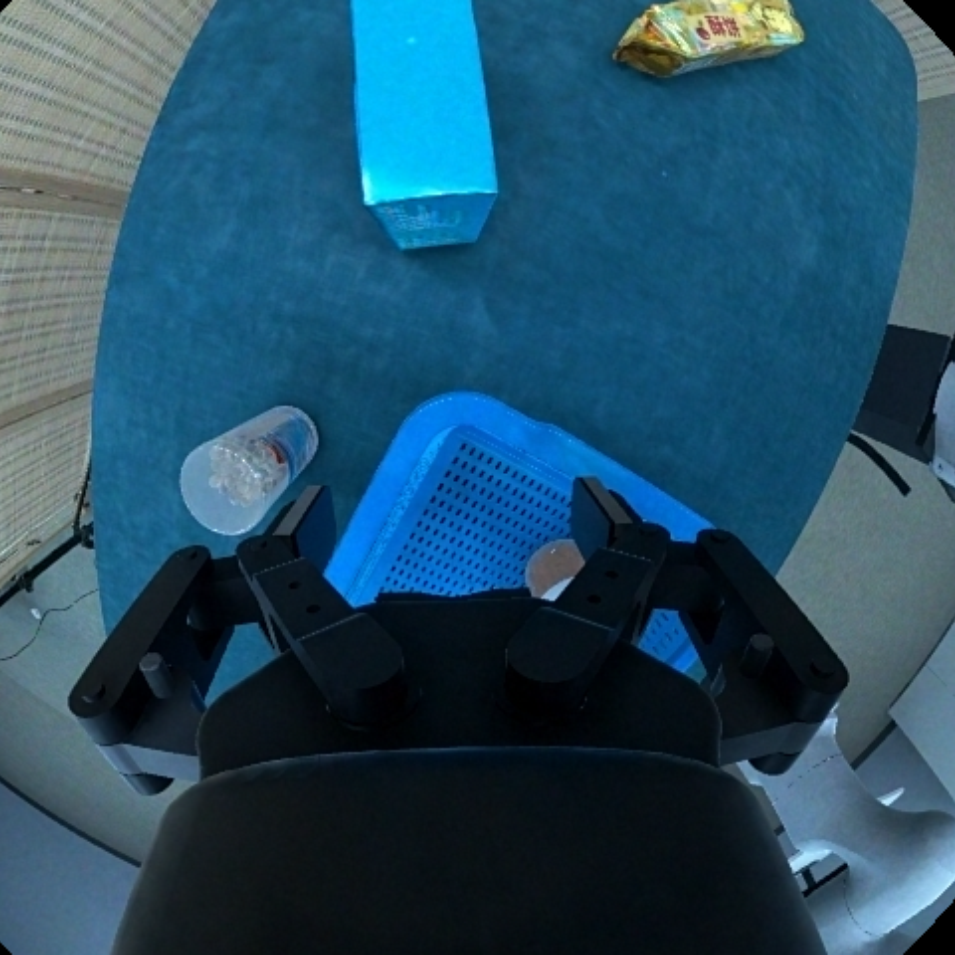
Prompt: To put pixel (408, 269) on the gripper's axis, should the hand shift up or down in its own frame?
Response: up

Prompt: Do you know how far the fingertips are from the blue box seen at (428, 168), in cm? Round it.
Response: 13

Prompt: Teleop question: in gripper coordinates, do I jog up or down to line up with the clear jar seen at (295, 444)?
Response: down

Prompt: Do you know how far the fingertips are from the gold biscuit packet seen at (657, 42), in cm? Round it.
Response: 34

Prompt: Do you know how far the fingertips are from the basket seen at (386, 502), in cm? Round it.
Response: 9

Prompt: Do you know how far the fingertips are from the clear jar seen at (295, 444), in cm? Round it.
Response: 17

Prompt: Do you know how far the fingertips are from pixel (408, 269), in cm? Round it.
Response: 21

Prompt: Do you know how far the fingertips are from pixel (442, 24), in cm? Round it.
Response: 20

